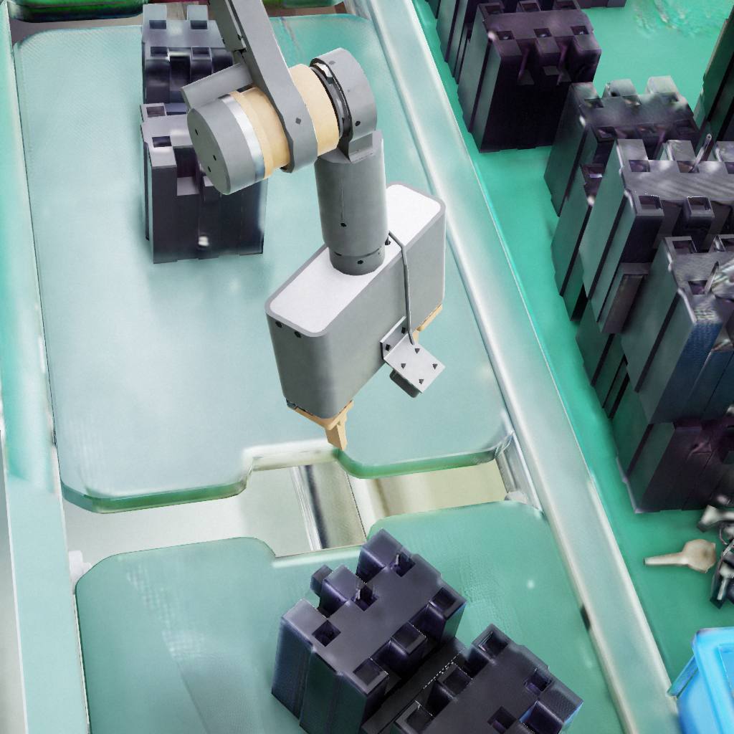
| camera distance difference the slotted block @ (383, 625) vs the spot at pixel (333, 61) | 193 millimetres |
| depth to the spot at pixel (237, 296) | 1295 millimetres |
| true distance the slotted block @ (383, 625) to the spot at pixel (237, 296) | 434 millimetres |
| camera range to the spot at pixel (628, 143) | 1091 millimetres |
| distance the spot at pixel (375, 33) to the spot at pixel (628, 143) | 538 millimetres |
